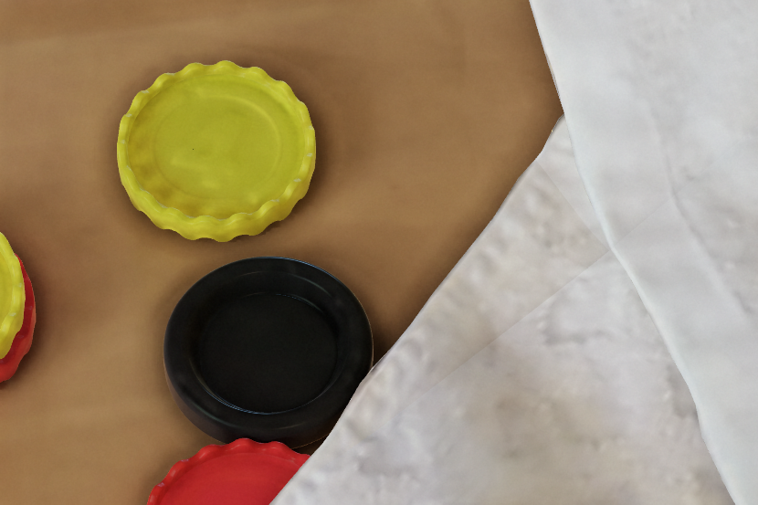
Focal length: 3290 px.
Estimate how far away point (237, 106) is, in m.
0.529
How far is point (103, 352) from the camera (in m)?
0.505
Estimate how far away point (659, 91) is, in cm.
52.2
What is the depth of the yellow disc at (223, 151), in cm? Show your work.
True span ≈ 3.1 cm
Opposite edges: (116, 151), (315, 151)
Span in pixels = 315 - 116 = 199 px
Depth = focal length · true span / span in pixels = 3290 · 3.1 / 199 = 51.3 cm
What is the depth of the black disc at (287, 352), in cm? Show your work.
True span ≈ 3.2 cm
Opposite edges: (163, 342), (373, 360)
Span in pixels = √((373 - 163)² + (360 - 342)²) = 211 px
Depth = focal length · true span / span in pixels = 3290 · 3.2 / 211 = 49.9 cm
